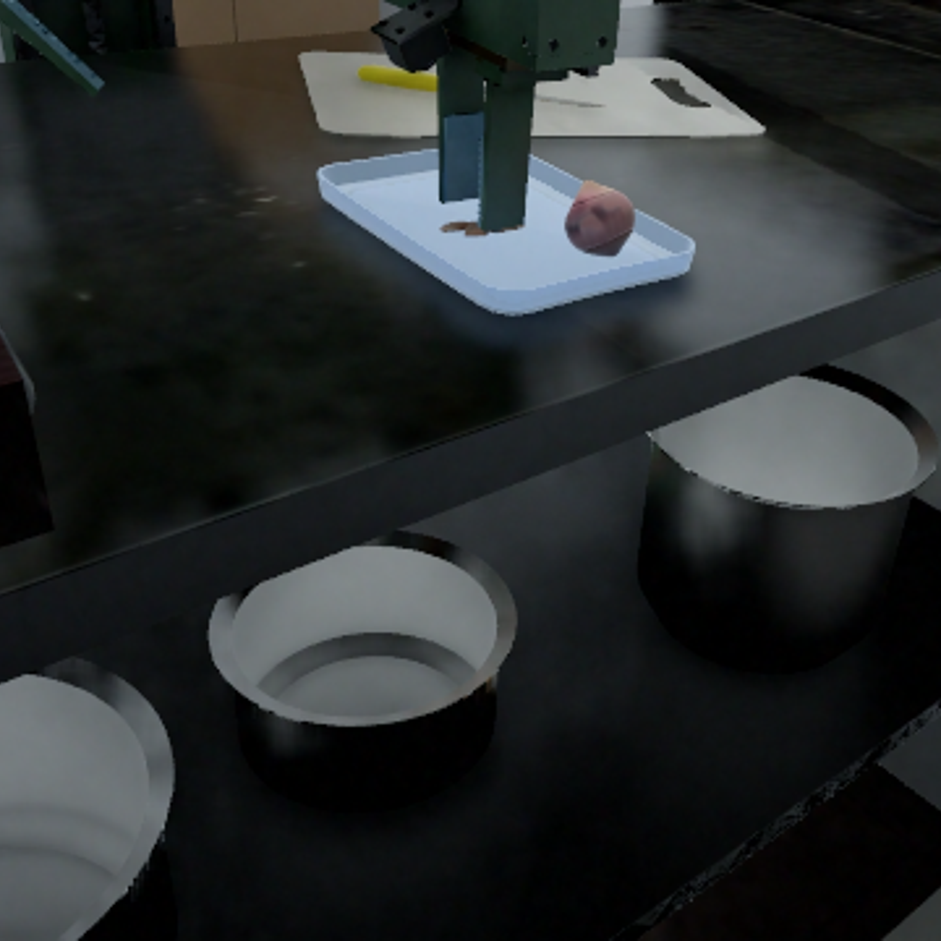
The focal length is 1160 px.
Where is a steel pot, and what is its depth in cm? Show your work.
Location: (803, 552)
Endpoints: (648, 466), (893, 559)
Span in the image = √((893 − 648)² + (559 − 466)²) = 262 px
Physical span ≈ 21.3 cm
Distance = focal length × physical span / span in the image = 1160 × 21.3 / 262 = 94.3 cm
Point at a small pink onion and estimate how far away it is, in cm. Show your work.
Location: (612, 223)
Endpoints: (584, 253), (615, 191)
Span in the image = √((615 − 584)² + (253 − 191)²) = 69 px
Physical span ≈ 3.4 cm
Distance = focal length × physical span / span in the image = 1160 × 3.4 / 69 = 57.2 cm
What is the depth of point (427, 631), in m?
0.949
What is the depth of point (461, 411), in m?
0.464
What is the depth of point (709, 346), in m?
0.534
